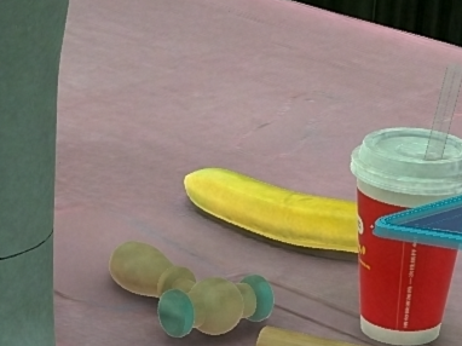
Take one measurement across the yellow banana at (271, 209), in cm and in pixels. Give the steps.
Real size ≈ 3.6 cm
Endpoints: (265, 235), (277, 187)
Size in the image = √((277 − 265)² + (235 − 187)²) = 49 px
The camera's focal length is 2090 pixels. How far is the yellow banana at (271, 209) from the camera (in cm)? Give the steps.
Depth = focal length × real size / size in the image = 2090 × 3.6 / 49 = 153.6 cm
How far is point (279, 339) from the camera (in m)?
1.275
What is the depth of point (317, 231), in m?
1.460
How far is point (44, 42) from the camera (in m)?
0.959
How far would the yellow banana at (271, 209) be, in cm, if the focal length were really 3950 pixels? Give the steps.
Depth = focal length × real size / size in the image = 3950 × 3.6 / 49 = 290.2 cm
